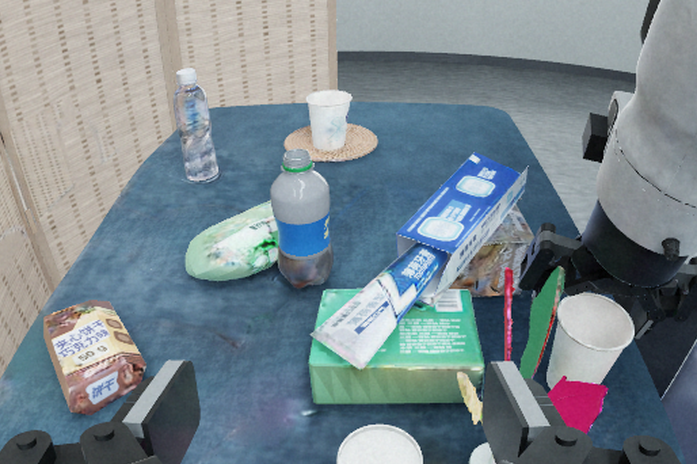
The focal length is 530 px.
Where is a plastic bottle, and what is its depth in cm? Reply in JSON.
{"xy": [304, 205], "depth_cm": 49.9}
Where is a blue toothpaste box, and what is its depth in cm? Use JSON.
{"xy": [450, 220], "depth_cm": 49.6}
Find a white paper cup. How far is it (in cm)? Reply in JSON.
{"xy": [322, 109], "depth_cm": 77.0}
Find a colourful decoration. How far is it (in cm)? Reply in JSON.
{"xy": [541, 326], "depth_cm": 33.9}
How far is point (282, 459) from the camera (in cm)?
42.1
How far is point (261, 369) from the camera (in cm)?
49.3
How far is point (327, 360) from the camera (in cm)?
42.5
